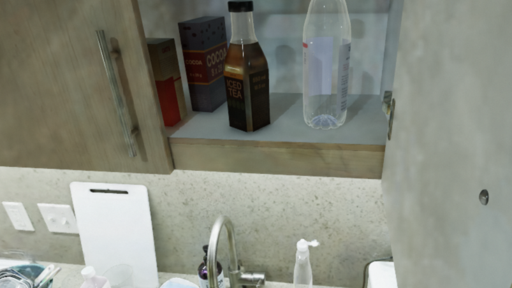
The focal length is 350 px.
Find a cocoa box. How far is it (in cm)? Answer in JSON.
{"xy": [207, 57], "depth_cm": 67.7}
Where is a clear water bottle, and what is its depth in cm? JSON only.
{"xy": [322, 60], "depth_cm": 56.4}
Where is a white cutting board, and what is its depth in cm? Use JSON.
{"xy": [126, 228], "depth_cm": 108.0}
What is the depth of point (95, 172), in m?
1.04
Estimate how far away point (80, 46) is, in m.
0.54
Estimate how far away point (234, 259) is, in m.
1.04
